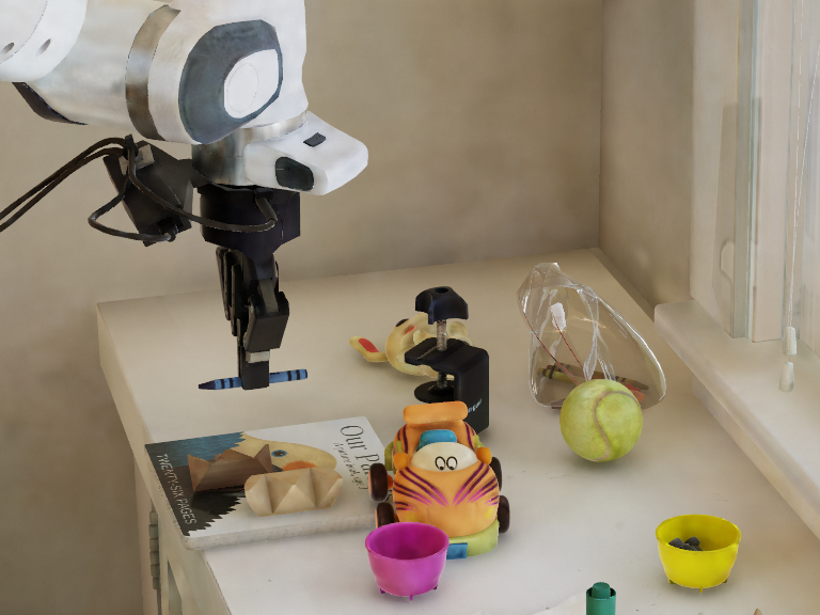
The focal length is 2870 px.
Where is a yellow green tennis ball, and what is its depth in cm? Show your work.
Location: (595, 407)
Edge pixels: (559, 420), (642, 420)
Apparent size = 642 − 559 = 83 px
Physical size ≈ 6.4 cm
Depth = focal length × physical size ÷ apparent size = 2870 × 6.4 ÷ 83 = 221.3 cm
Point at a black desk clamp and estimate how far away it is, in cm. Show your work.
Location: (468, 373)
Edge pixels: (404, 360), (488, 360)
Apparent size = 488 − 404 = 84 px
Physical size ≈ 6.7 cm
Depth = focal length × physical size ÷ apparent size = 2870 × 6.7 ÷ 84 = 228.9 cm
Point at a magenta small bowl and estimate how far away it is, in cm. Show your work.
Location: (421, 549)
Edge pixels: (367, 552), (444, 567)
Apparent size = √((444 − 367)² + (567 − 552)²) = 78 px
Physical size ≈ 5.6 cm
Depth = focal length × physical size ÷ apparent size = 2870 × 5.6 ÷ 78 = 206.1 cm
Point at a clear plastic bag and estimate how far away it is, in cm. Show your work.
Location: (548, 303)
Edge pixels: (529, 345), (637, 329)
Apparent size = √((637 − 529)² + (345 − 329)²) = 109 px
Physical size ≈ 9.1 cm
Depth = focal length × physical size ÷ apparent size = 2870 × 9.1 ÷ 109 = 239.6 cm
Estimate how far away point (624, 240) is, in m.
2.583
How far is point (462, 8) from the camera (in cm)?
254.6
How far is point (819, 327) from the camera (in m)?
2.221
